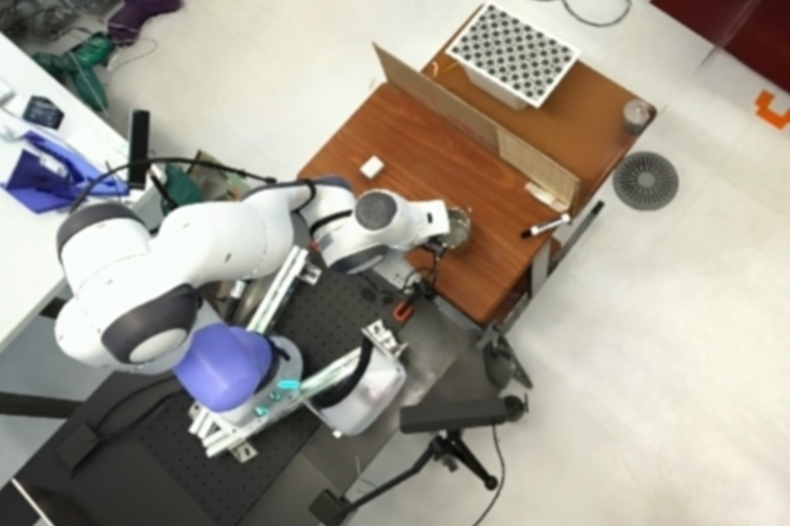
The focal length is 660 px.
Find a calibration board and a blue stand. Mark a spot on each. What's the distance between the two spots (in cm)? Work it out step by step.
Calibration board: at (524, 49), depth ≈ 173.0 cm
Blue stand: at (57, 185), depth ≈ 158.3 cm
Gap in the image plane ≈ 119.0 cm
Depth gap = 173.0 - 158.3 = 14.7 cm
Total distance = √(gap in the image plane² + depth gap²) = √(119.0² + 14.7²) = 119.9 cm
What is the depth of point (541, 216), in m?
1.57
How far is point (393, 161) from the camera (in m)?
1.64
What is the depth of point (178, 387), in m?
1.51
